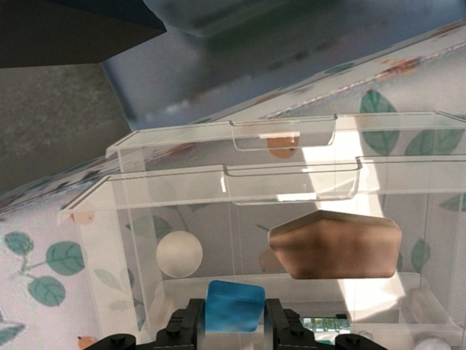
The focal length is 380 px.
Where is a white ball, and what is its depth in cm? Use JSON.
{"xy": [178, 256], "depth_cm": 19.8}
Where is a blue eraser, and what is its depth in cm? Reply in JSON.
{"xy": [241, 299], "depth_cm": 17.2}
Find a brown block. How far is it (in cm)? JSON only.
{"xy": [354, 235], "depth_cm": 19.7}
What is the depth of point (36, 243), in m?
0.309
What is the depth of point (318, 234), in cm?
19.8
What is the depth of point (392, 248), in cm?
19.8
